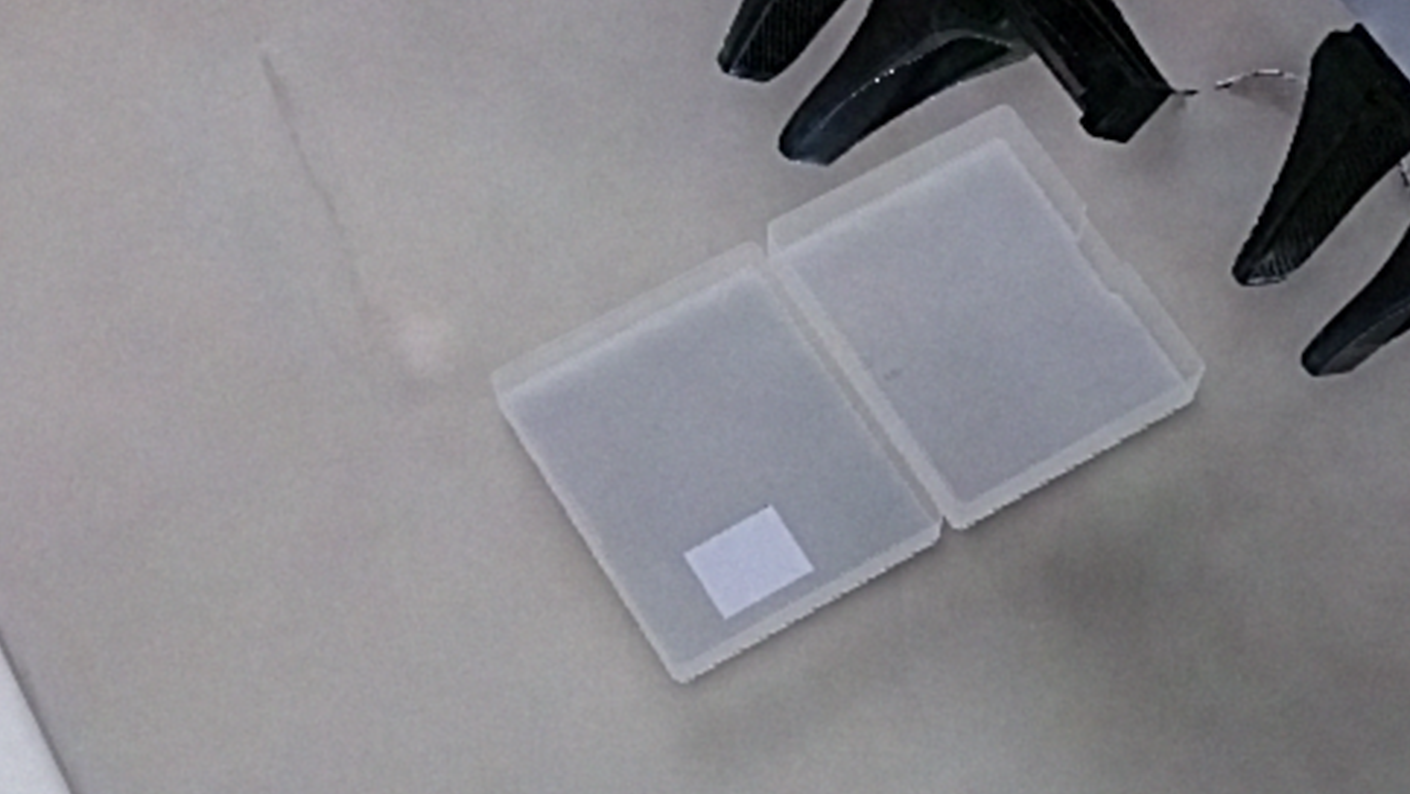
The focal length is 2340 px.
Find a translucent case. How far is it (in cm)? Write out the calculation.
Position in the image: (859, 439)
Opposite edges: (581, 531), (1104, 242)
Size in pixels = sqrt((1104 - 581)**2 + (531 - 242)**2) = 598 px
Real size ~ 18.4 cm
Distance from the camera = focal length * real size / size in pixels = 2340 * 18.4 / 598 = 72.0 cm
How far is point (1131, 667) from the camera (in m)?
0.68
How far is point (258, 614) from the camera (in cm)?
66.8
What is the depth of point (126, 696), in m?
0.66
